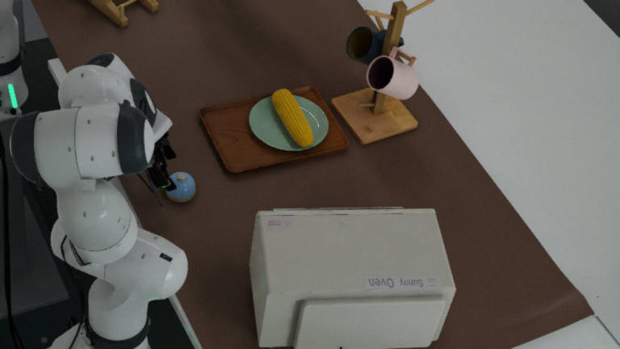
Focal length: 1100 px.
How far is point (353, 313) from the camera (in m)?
2.034
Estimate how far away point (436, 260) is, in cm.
208.7
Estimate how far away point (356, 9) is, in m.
2.897
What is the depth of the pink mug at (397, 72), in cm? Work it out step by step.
Actual size ≈ 11.7 cm
Opposite edges: (370, 63), (418, 80)
Apparent size = √((418 − 370)² + (80 − 63)²) = 51 px
Depth = focal length × actual size / apparent size = 1100 × 11.7 / 51 = 252.4 cm
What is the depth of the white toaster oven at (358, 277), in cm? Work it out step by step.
Actual size ≈ 38.5 cm
Opposite edges: (251, 279), (452, 276)
Apparent size = √((452 − 251)² + (279 − 276)²) = 201 px
Depth = focal length × actual size / apparent size = 1100 × 38.5 / 201 = 210.7 cm
